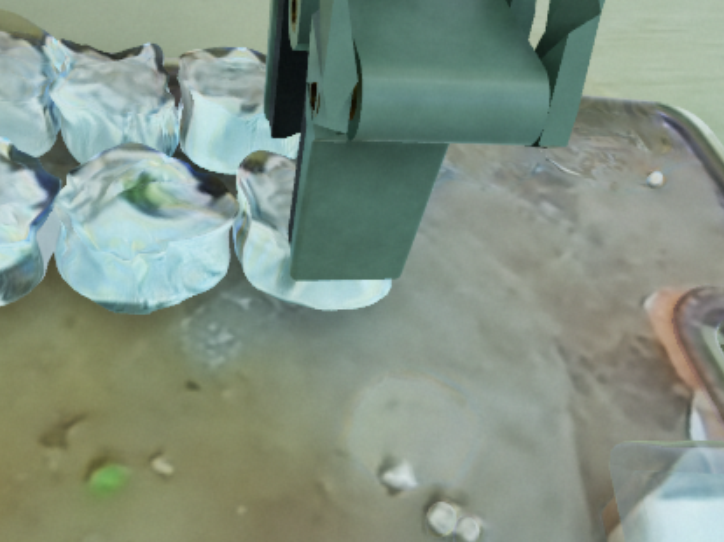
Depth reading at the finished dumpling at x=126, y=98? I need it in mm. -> 187
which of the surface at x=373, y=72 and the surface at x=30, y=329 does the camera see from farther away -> surface at x=30, y=329
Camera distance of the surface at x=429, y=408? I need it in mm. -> 163
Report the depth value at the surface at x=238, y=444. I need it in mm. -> 148
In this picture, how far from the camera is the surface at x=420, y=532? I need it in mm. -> 143
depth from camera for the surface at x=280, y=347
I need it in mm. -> 167
